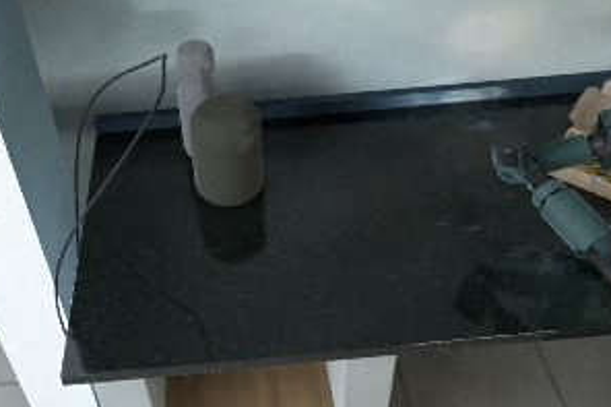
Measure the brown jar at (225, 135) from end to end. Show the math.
Physical size ≈ 20.6 cm
Edge pixels: (220, 95), (234, 204)
Size in the image = sqrt((234 - 220)^2 + (204 - 95)^2) = 110 px
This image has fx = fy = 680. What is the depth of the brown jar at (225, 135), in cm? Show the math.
Depth = focal length * physical size / size in the image = 680 * 20.6 / 110 = 127.3 cm
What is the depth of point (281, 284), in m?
1.135
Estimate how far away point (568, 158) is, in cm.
107.7
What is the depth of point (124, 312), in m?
1.108
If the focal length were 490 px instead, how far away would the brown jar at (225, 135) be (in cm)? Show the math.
Depth = focal length * physical size / size in the image = 490 * 20.6 / 110 = 91.8 cm
